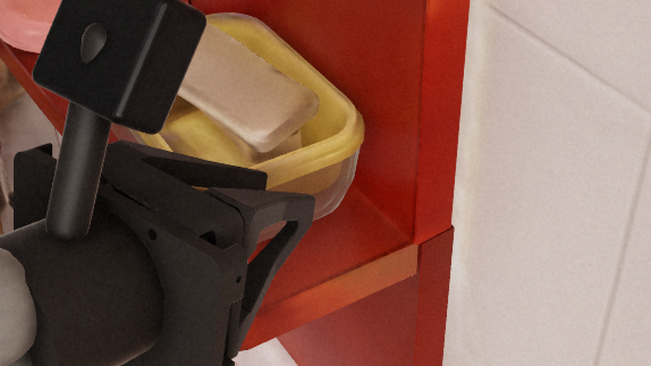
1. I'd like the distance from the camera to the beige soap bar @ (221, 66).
49.7 cm.
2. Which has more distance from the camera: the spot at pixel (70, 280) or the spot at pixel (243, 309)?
The spot at pixel (243, 309).
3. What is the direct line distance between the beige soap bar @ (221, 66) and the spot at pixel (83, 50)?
19.3 cm.
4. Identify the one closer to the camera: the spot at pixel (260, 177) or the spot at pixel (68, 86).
The spot at pixel (68, 86).
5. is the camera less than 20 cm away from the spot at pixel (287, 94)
No.
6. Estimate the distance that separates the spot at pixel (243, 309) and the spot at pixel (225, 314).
5.4 cm.
